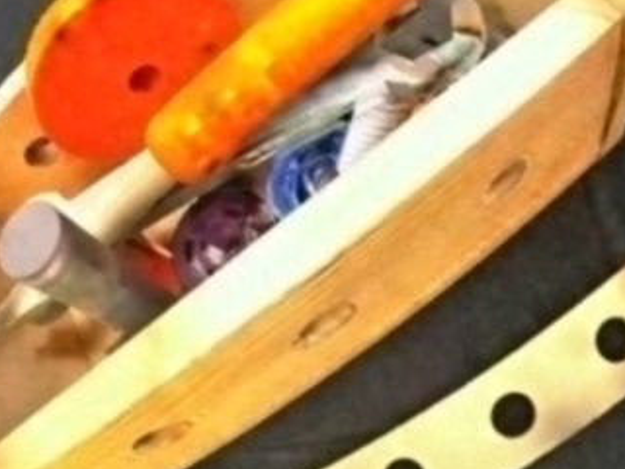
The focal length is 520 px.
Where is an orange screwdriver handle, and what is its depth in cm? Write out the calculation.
Location: (334, 6)
Opposite edges: (223, 52), (278, 115)
Size in pixels = sqrt((278 - 223)^2 + (115 - 52)^2) = 84 px
Actual size ≈ 1.9 cm
Distance = focal length * actual size / size in pixels = 520 * 1.9 / 84 = 11.8 cm
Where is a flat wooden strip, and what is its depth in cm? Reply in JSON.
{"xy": [469, 442], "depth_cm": 12.8}
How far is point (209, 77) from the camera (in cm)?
11.3
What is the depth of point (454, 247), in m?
0.121
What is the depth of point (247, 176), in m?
0.150
